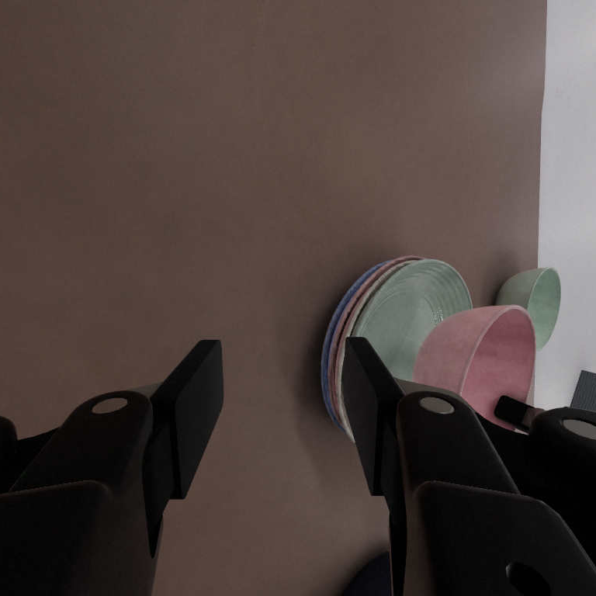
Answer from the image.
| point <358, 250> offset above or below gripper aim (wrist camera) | Up 2 cm |
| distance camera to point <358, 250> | 33 cm |
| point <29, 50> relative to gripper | Left 14 cm, up 14 cm, forward 11 cm |
